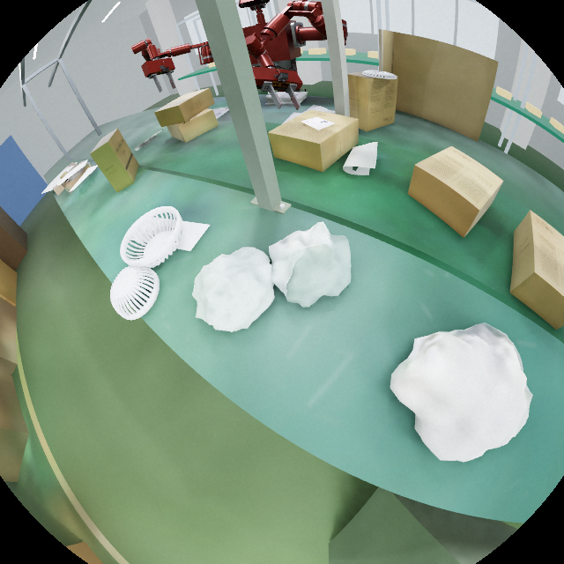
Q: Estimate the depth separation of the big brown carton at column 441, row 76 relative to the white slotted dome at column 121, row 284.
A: 0.095 metres.
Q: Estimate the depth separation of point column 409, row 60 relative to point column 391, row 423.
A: 0.267 metres.
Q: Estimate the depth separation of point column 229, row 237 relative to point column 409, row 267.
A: 0.101 metres.
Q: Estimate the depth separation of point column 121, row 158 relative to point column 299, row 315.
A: 0.276 metres.
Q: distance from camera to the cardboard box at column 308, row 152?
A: 0.536 metres.
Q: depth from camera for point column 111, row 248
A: 0.564 metres.
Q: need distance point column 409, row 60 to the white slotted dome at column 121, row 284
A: 1.235 metres.
